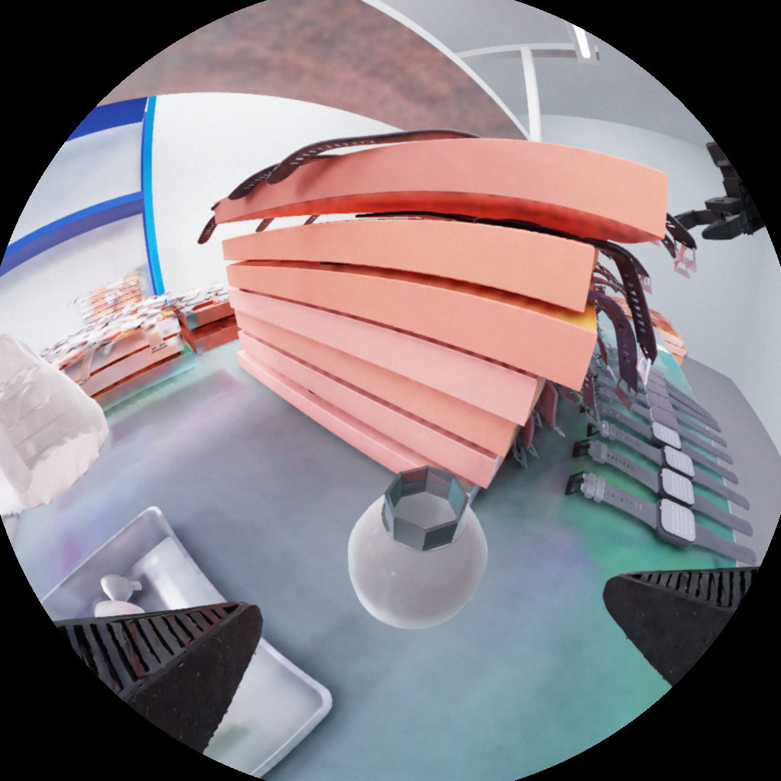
[request] fingertips to the watch located at (679, 526), forward component along the tool axis only?
1: 10.9 cm
2: 7.1 cm
3: 4.6 cm
[reply] 3
[request] I need the distance from the fingertips to the tray located at (441, 247).
1: 7.4 cm
2: 12.4 cm
[reply] 2
[request] Say the depth of the watches located at (645, 339).
1: 5.0 cm
2: 21.5 cm
3: 10.3 cm
4: 2.4 cm
[reply] 3
